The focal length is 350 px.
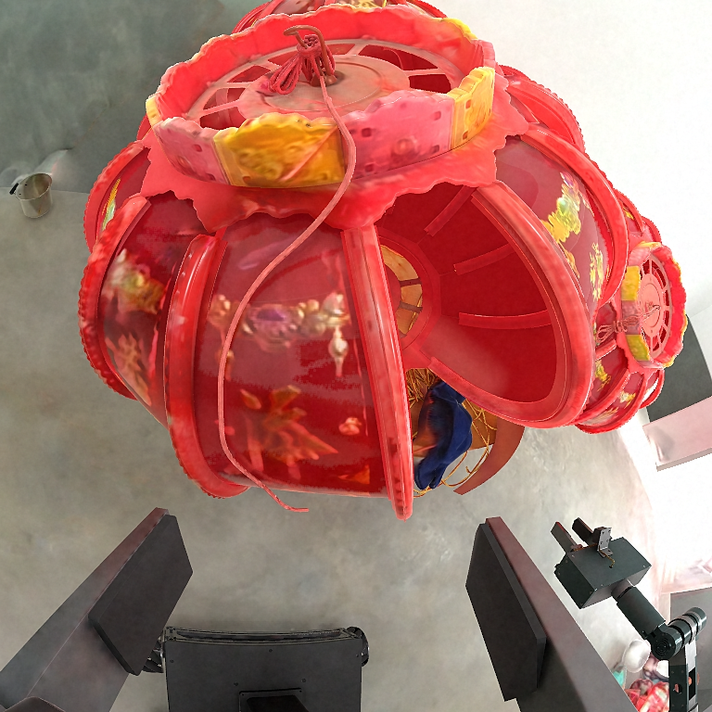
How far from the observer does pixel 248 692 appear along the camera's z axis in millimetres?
570

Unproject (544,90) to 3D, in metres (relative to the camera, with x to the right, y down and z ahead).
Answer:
(0.174, -0.244, 0.224)

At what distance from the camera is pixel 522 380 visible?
372 millimetres

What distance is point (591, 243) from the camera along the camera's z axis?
20.3cm

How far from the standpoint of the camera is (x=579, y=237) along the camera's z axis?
0.642ft

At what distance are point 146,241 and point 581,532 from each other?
0.715 metres

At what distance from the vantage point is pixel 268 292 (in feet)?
0.576

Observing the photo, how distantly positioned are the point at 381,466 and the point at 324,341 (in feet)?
0.288

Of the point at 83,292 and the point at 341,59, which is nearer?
the point at 83,292

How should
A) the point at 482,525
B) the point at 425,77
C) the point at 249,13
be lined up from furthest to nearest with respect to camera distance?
the point at 249,13, the point at 425,77, the point at 482,525

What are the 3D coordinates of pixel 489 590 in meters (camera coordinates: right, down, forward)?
(0.032, 0.055, 0.065)

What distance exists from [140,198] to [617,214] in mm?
363

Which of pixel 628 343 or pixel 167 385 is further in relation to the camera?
pixel 628 343

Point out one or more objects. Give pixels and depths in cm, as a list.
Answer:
- thin curved red strip [502,455]: 61.1 cm
- pot [35,195]: 99.5 cm

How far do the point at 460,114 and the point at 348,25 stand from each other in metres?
0.219

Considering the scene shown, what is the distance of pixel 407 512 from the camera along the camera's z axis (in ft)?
0.714

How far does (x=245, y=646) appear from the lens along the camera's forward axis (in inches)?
25.36

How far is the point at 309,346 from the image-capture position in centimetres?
17.5
